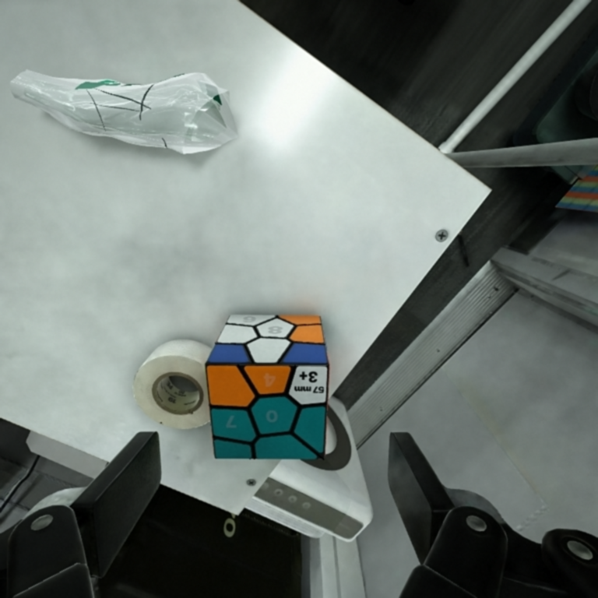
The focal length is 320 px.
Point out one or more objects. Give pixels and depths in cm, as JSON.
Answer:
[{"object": "puzzle cube", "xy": [279, 410], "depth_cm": 15.4}]

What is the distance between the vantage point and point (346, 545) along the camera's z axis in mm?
945

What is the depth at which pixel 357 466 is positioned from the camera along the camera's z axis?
88.0 centimetres

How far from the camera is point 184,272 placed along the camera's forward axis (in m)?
0.190

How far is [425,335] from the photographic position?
3.586 feet

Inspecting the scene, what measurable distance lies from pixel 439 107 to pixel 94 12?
0.941 metres

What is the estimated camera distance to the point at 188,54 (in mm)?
153

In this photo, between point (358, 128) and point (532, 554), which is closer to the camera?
point (532, 554)

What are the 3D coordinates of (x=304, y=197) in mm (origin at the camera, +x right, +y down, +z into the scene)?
(3, -56, 176)

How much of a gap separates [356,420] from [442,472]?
0.382 metres

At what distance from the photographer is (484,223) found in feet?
3.185

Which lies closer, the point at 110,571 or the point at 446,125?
the point at 110,571

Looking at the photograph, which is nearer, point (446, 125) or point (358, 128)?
point (358, 128)

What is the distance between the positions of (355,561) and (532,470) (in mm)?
559

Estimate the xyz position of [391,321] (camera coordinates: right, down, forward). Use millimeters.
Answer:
(312, 78, 1084)

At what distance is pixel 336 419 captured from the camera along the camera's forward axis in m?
1.028

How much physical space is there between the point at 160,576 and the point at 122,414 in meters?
0.726

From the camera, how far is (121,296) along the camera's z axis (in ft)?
0.641
